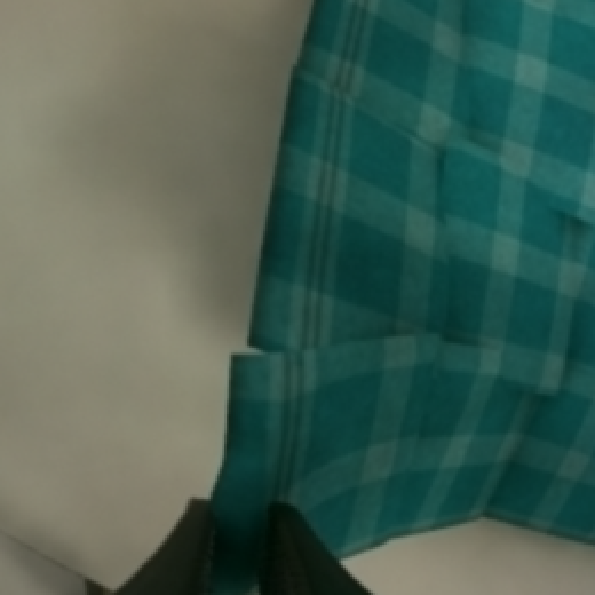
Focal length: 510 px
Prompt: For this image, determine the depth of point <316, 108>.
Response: 15.4 centimetres.

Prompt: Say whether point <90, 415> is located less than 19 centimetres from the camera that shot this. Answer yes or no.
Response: No.

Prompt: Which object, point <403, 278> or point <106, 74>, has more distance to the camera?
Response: Point <106, 74>.

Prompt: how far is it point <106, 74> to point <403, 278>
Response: 22.1 centimetres.

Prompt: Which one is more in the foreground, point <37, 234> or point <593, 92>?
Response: Point <593, 92>.

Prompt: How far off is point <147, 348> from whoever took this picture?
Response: 29.6 centimetres.

